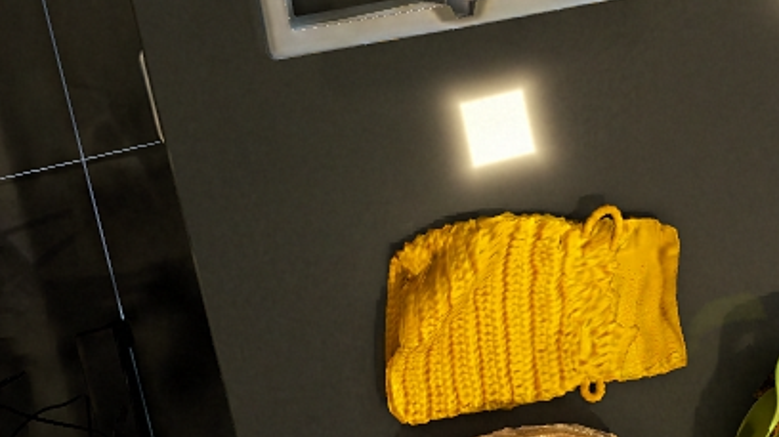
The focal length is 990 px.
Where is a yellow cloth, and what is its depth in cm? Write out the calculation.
Position in the image: (564, 306)
Edges: (385, 328), (675, 291)
Size in pixels = sqrt((675 - 385)^2 + (328 - 291)^2) = 292 px
Actual size: about 26.5 cm
Distance from the camera = focal length * actual size / size in pixels = 990 * 26.5 / 292 = 89.8 cm
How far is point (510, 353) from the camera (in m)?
0.877
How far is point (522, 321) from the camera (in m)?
0.878
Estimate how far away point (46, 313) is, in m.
1.673
